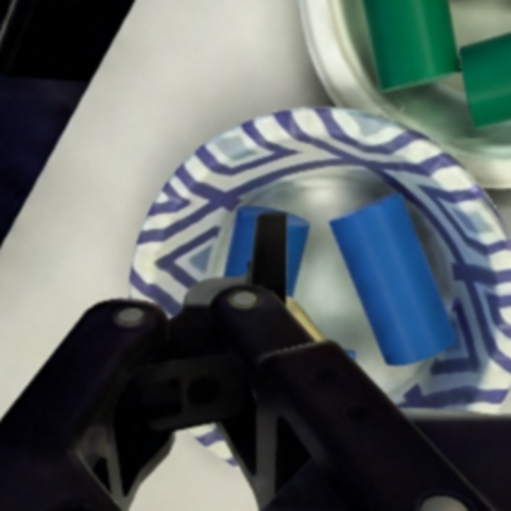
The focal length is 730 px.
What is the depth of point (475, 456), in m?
0.093
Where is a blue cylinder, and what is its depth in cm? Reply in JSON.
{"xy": [384, 224], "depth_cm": 26.1}
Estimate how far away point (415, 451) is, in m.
0.084
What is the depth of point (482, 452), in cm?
9.4
